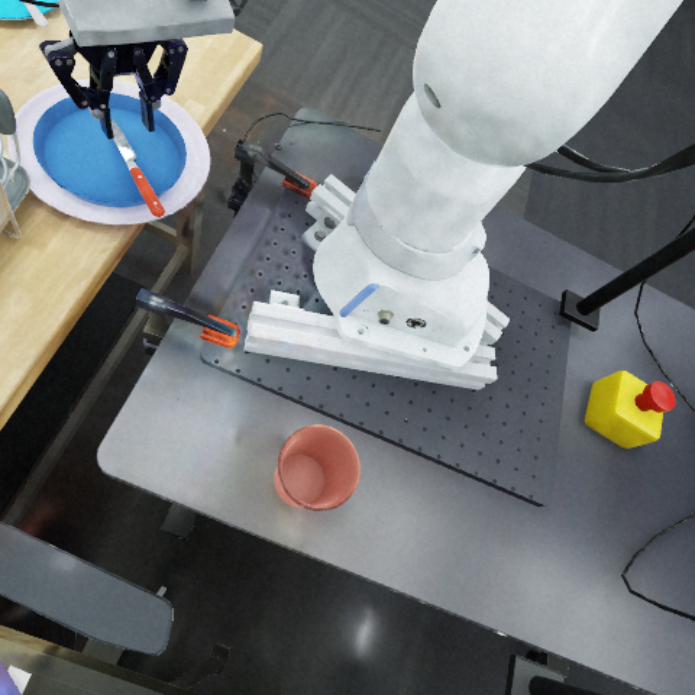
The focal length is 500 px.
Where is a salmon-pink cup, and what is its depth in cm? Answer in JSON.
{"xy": [306, 481], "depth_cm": 54.3}
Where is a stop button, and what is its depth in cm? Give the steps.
Pixel: (610, 400)
Endpoints: (611, 441), (640, 381)
Span in the image = sqrt((640 - 611)^2 + (441 - 381)^2) = 67 px
Physical span ≈ 9.0 cm
Distance = focal length * physical span / span in the image = 500 * 9.0 / 67 = 67.2 cm
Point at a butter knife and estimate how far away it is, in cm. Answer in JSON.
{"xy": [152, 201], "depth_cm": 63.0}
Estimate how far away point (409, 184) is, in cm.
40.0
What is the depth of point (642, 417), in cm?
64.8
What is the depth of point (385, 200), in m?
0.430
